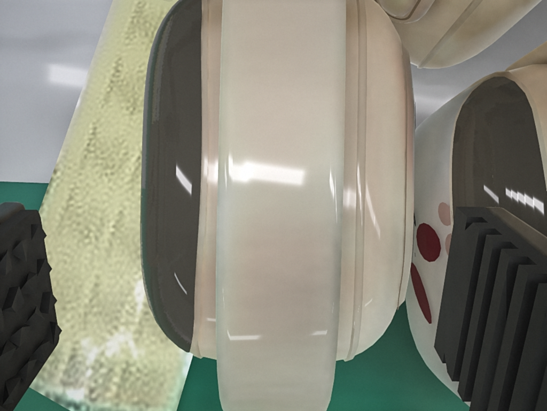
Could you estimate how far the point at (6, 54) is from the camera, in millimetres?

I'd estimate 200 mm.

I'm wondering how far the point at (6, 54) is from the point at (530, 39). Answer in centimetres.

~22.3 cm

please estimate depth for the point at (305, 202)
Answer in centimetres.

7.4 cm, roughly.

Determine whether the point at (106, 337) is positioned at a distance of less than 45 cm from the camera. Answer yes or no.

Yes.

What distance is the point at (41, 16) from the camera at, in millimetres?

The camera is 202 mm from the point at (41, 16).

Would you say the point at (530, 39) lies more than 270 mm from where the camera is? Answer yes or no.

No.

